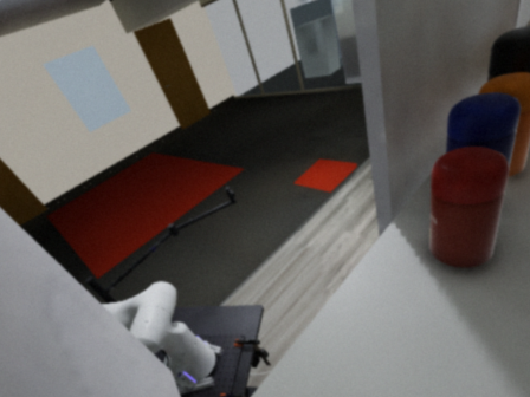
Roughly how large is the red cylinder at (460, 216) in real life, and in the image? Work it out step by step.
Real span ≈ 8.7 cm
Edge pixels: (451, 265), (475, 146)
Apparent span = sqrt((475 - 451)^2 + (265 - 146)^2) = 121 px
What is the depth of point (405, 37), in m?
0.25
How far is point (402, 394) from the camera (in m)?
0.18
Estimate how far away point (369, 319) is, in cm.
22.1
